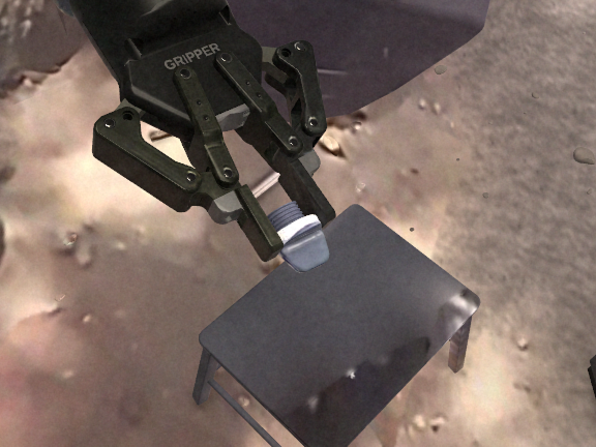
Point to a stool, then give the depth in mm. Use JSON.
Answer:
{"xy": [290, 356], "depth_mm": 704}

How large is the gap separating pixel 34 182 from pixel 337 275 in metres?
0.542

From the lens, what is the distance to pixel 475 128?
3.802ft

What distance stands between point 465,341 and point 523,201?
34.8cm

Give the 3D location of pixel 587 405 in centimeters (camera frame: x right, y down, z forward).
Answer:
(38.8, 24.4, 90.5)

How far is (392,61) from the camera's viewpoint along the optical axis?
0.941 meters

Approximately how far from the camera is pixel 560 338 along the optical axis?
95.5cm

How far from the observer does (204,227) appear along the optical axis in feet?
3.332

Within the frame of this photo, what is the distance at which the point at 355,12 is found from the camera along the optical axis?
0.894 m

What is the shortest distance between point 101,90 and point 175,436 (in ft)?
1.972

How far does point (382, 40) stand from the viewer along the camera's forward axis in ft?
3.012

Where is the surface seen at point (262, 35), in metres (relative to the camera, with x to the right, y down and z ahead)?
(-0.051, -0.269, 0.970)

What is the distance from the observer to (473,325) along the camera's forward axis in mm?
958

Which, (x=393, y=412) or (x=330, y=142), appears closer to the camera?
(x=393, y=412)

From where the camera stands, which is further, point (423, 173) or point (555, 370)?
point (423, 173)

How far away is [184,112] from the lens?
1.134ft

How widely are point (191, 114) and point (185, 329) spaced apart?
629 mm

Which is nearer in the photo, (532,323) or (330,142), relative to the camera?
(532,323)

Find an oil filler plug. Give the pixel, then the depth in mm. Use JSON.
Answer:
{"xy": [307, 250], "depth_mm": 351}
